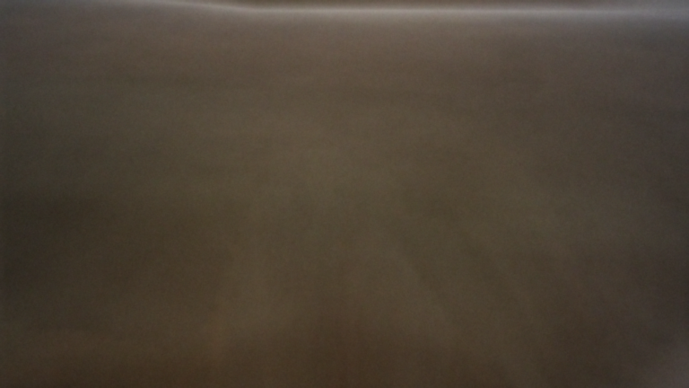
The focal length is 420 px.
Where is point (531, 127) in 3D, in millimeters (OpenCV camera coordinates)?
(31, -11, 70)

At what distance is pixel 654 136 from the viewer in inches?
2.81

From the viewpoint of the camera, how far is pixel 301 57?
8.5 centimetres

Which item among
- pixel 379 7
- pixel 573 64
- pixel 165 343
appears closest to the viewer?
pixel 165 343

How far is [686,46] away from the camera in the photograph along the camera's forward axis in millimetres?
99

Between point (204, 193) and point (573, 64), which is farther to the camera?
point (573, 64)

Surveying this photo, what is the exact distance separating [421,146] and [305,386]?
0.138 feet

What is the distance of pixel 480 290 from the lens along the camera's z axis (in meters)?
0.042

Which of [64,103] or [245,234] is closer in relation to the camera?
[245,234]

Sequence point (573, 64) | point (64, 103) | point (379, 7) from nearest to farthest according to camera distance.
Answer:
point (64, 103)
point (573, 64)
point (379, 7)

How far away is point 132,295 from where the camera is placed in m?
0.036

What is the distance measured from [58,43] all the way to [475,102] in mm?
83

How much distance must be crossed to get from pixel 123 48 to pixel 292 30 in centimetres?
3.6

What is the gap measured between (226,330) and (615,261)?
4.3cm

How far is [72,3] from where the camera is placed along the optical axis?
0.358 ft

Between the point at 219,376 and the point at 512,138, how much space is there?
5.6 centimetres

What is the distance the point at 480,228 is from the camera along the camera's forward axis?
1.98 inches

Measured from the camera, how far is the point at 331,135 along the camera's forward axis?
6.3cm

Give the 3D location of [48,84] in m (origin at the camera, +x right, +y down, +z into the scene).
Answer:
(-0.050, -0.018, 0.070)

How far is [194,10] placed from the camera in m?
0.111

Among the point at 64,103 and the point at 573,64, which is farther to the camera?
the point at 573,64

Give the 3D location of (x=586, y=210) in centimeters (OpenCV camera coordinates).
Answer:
(3.2, 0.2, 5.5)

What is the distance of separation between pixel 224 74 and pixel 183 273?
5.0cm
